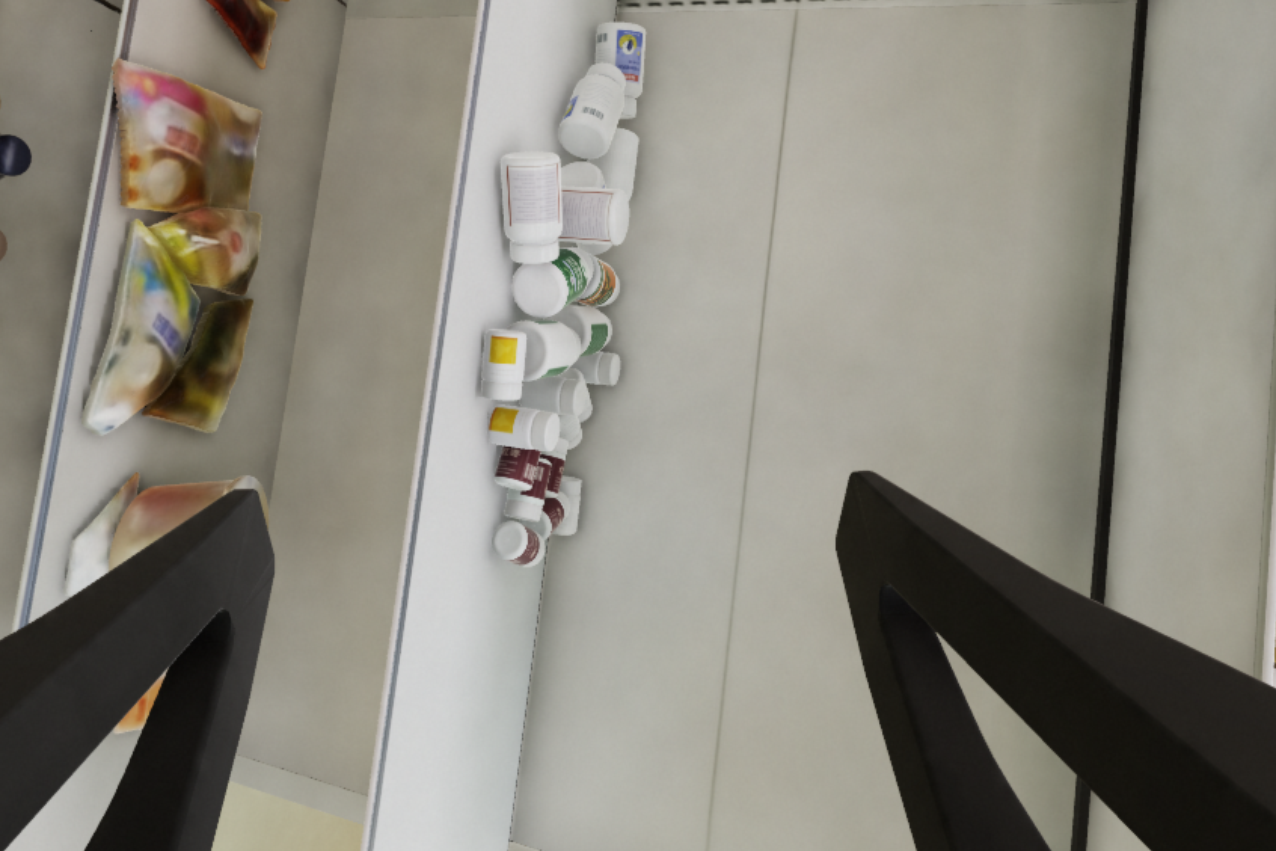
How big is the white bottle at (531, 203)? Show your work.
True span ≈ 7.5 cm
Edge pixels: (530, 152), (533, 245)
Apparent span = √((533 − 530)² + (245 − 152)²) = 93 px
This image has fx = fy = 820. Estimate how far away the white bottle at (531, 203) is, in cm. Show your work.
Depth = focal length × true span / apparent span = 820 × 7.5 / 93 = 66.1 cm
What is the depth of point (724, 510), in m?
0.793
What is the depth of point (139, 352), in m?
0.710
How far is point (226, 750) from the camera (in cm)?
9.4
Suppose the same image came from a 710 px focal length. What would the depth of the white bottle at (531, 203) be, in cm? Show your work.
Depth = focal length × true span / apparent span = 710 × 7.5 / 93 = 57.3 cm
